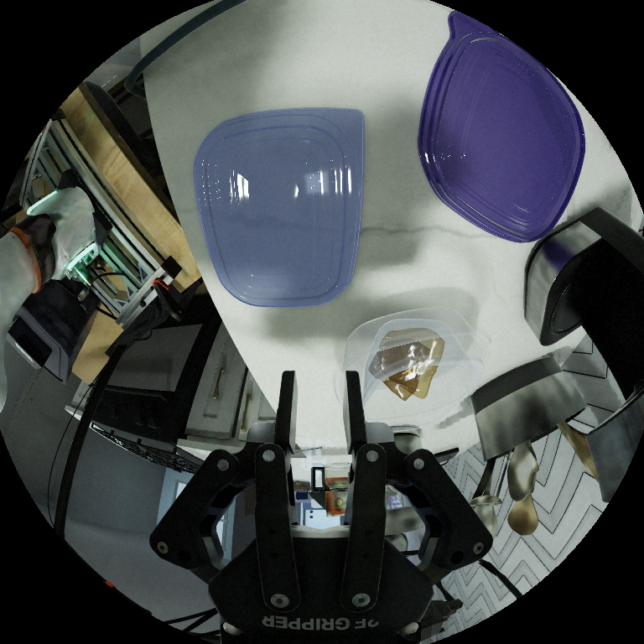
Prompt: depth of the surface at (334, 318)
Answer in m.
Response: About 0.226 m.

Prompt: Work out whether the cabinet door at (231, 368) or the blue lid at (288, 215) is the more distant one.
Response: The cabinet door.

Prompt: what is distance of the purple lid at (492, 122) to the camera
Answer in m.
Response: About 0.089 m.

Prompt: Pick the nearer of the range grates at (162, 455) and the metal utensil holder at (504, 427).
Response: The metal utensil holder.

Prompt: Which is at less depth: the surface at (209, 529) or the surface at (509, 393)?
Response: The surface at (209, 529).

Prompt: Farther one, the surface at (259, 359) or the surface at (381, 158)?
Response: The surface at (259, 359).

